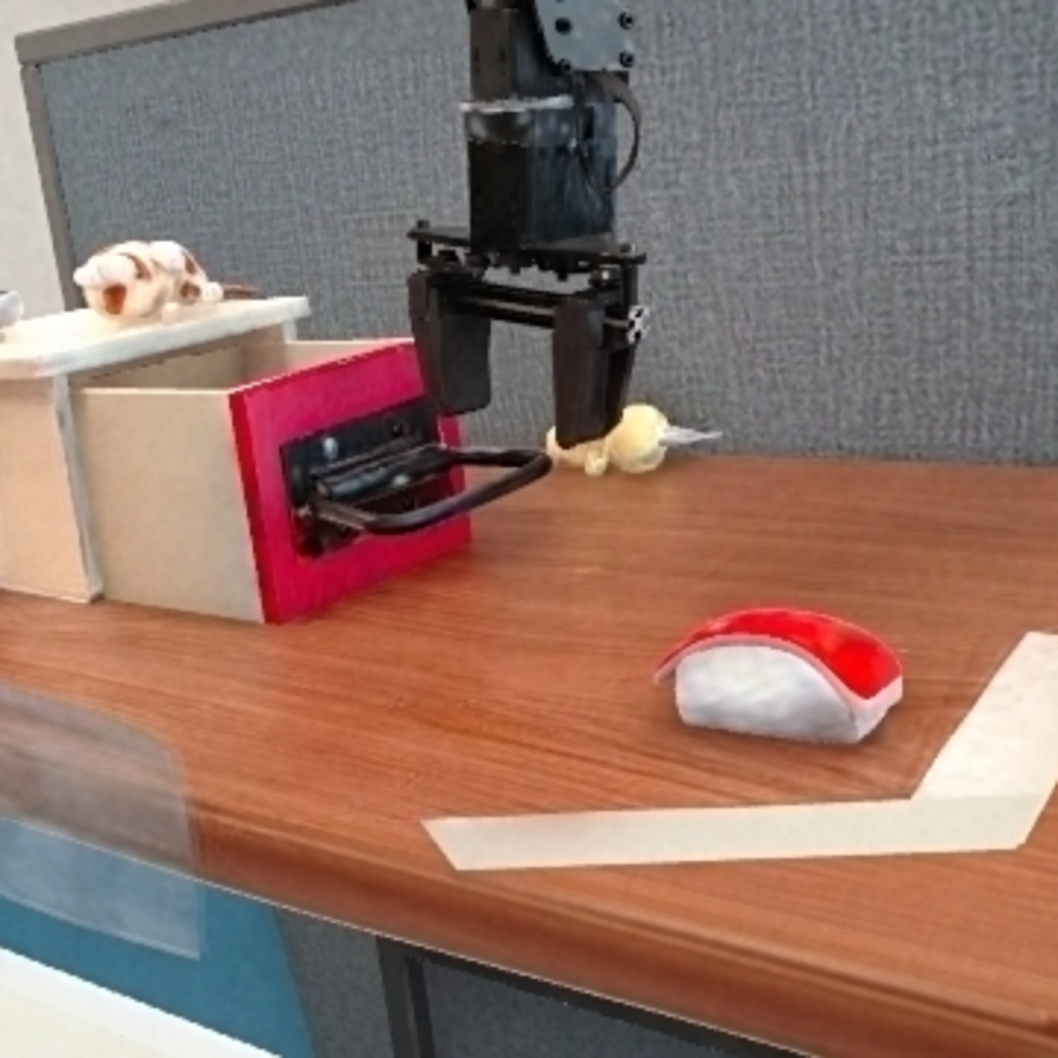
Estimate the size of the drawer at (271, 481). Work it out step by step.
Actual span ≈ 15.5 cm
Opposite edges: (91, 515), (468, 446)
Apparent span = √((468 - 91)² + (515 - 446)²) = 383 px
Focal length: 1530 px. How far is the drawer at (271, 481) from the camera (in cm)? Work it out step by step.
Depth = focal length × actual span / apparent span = 1530 × 15.5 / 383 = 61.9 cm
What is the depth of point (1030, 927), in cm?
30.9
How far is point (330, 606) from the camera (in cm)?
58.1
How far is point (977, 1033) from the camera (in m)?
0.29
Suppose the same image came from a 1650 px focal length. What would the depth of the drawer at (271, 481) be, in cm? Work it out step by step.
Depth = focal length × actual span / apparent span = 1650 × 15.5 / 383 = 66.8 cm
